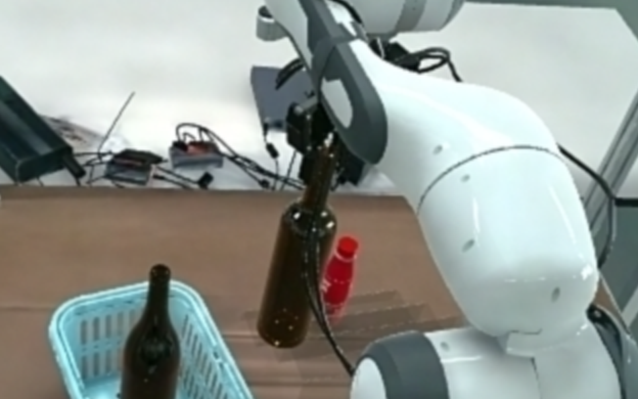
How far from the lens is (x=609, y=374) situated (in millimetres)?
689

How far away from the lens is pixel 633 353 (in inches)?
27.76

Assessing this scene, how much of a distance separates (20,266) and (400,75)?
1068 millimetres

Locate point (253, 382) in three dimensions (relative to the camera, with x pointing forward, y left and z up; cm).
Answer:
(153.3, 10.5, -29.4)

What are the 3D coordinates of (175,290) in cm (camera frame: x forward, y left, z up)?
(141.4, 21.4, -13.5)

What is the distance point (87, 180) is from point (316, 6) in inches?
44.00

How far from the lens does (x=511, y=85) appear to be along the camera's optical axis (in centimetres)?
232.4

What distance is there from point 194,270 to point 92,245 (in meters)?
0.190

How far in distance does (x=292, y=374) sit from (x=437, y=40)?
1.135m

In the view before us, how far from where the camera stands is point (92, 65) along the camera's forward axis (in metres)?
2.102

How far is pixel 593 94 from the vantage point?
7.710ft

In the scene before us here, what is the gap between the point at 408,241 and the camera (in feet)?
6.091

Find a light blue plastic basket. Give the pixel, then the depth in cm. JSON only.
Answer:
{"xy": [182, 300], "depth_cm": 142.1}

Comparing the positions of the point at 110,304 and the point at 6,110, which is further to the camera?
the point at 6,110

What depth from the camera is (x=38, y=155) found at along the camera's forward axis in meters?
1.764

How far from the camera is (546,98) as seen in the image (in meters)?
2.305
